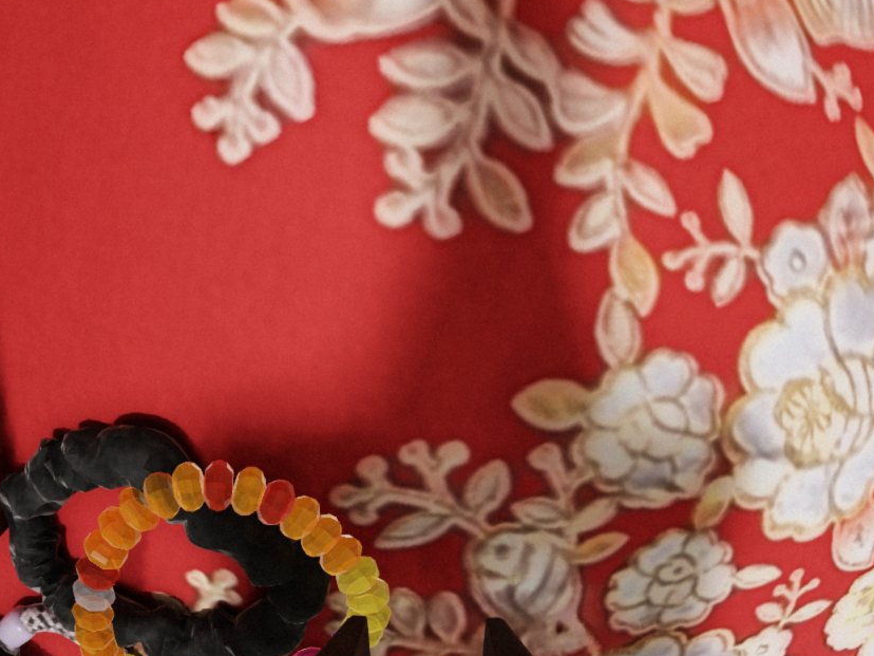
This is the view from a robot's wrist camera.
Pixel [403, 328] closer than 10 cm to the fingertips? yep
What planar nudge makes the fingers point straight at pixel [673, 634] in centimetres? A rough figure will do. 6 to the right and 1 down
What movement along the gripper's own three axes takes its tips to pixel [529, 360] in centimetres? A rough figure will do. 2 to the right, 5 up and 1 forward
